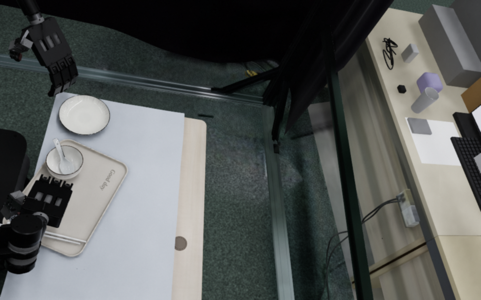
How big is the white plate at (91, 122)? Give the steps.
Actual size ≈ 17.8 cm
Edges: (58, 114), (109, 114)
Apparent size = 109 - 58 = 51 px
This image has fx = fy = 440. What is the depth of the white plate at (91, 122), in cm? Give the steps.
Distance from the camera = focal length · actual size / apparent size = 440 · 17.8 / 51 = 153.6 cm
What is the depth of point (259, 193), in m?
2.478
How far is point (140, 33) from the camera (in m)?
2.761
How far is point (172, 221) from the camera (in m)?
1.546
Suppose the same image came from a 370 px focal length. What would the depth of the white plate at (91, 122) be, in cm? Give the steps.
Distance from the camera = focal length · actual size / apparent size = 370 · 17.8 / 51 = 129.1 cm
